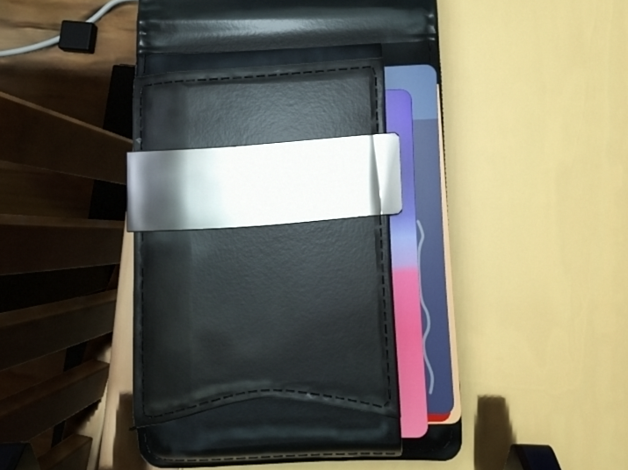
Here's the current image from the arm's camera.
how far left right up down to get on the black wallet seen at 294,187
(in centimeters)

Shift 0.3 centimetres to the right and 3.0 centimetres up.

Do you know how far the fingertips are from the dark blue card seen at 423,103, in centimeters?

The gap is 8.0 centimetres.

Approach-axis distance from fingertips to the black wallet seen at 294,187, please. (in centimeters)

Looks like 4.0 centimetres.

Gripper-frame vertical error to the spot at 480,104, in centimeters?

Roughly 4.2 centimetres up.

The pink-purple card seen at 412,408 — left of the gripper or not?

Nope.

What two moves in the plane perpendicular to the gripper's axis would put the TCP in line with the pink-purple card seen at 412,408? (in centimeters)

In gripper coordinates, pointing the fingers straight at the pink-purple card seen at 412,408 calls for a shift of 3.1 centimetres to the right and 1.4 centimetres down.

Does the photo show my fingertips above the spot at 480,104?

Nope.

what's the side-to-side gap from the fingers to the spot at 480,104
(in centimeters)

Should be 5.4 centimetres to the right.

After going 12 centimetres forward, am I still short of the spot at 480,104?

Nope.

